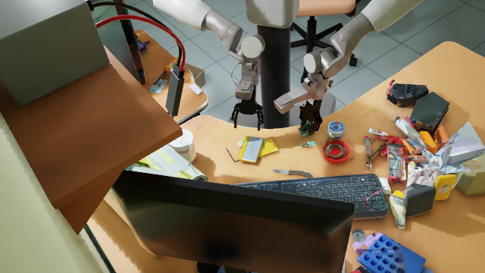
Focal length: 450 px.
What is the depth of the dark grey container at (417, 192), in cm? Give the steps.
Physical size ≈ 9.1 cm
Opposite edges: (415, 215), (422, 184)
Size in pixels = √((422 − 415)² + (215 − 184)²) = 32 px
Distance = focal length × physical size / size in pixels = 450 × 9.1 / 32 = 128.0 cm
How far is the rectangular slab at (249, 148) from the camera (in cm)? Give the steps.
Physical size ≈ 6.1 cm
Opposite edges: (242, 146), (259, 152)
Size in pixels = √((259 − 242)² + (152 − 146)²) = 18 px
Distance = focal length × physical size / size in pixels = 450 × 6.1 / 18 = 152.5 cm
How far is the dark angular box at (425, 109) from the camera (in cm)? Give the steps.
Physical size ≈ 9.5 cm
Opposite edges: (416, 103), (440, 119)
Size in pixels = √((440 − 416)² + (119 − 103)²) = 29 px
Distance = focal length × physical size / size in pixels = 450 × 9.5 / 29 = 147.4 cm
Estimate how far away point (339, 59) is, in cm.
126.5
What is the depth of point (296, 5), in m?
1.649
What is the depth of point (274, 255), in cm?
100.5
